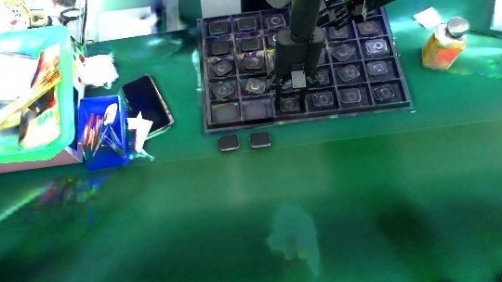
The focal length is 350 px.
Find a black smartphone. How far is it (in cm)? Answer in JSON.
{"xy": [154, 112], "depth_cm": 86.0}
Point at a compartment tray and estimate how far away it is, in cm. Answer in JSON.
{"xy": [251, 115], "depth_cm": 84.5}
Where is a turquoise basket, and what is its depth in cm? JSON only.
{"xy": [34, 46], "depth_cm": 75.4}
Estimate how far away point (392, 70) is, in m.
0.85
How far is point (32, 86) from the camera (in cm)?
72.0
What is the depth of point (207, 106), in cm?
84.5
